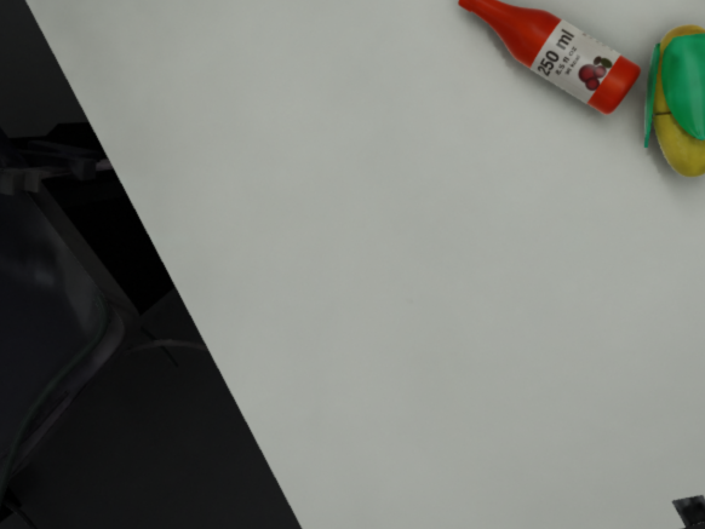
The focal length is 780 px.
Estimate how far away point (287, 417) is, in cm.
55.6
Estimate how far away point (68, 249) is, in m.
0.584
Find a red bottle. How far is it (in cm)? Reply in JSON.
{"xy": [594, 67], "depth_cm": 42.9}
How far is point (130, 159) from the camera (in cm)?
56.2
